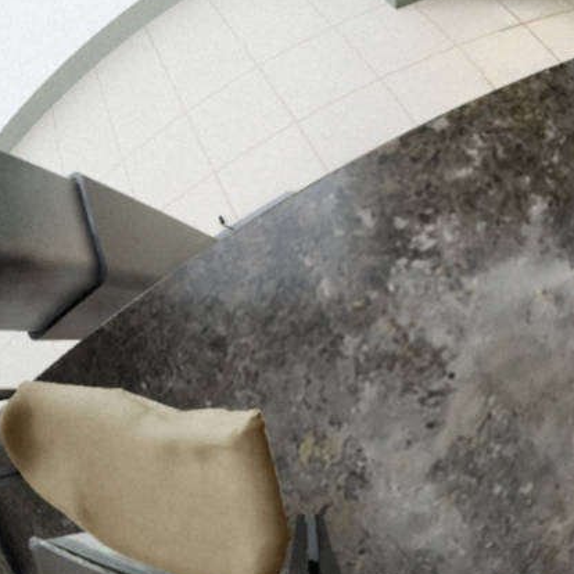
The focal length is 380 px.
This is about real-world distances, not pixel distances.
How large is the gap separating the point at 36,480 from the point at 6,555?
0.330 metres

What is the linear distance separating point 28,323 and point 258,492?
1.162ft

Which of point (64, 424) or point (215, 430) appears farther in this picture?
point (64, 424)

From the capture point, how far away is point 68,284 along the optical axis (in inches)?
13.74

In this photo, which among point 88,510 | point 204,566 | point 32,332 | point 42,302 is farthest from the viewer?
point 32,332

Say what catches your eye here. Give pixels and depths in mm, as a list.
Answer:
- beige dough (201, 491): 165 mm

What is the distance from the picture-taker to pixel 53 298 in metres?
0.355

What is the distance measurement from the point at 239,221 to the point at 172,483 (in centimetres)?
99.2

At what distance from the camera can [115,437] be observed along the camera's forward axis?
0.606ft

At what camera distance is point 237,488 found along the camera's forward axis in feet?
0.527

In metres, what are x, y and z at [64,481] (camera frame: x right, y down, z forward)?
(-0.144, 0.120, 0.194)

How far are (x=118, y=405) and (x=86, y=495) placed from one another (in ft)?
0.217

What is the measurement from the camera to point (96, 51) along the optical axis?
143.2cm

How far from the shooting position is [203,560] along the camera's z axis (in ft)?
0.530

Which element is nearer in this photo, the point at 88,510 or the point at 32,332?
the point at 88,510

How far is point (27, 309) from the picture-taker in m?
0.342

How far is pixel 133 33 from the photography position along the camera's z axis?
145.1 centimetres

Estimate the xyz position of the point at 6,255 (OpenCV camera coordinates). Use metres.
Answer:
(-0.232, -0.032, 0.260)
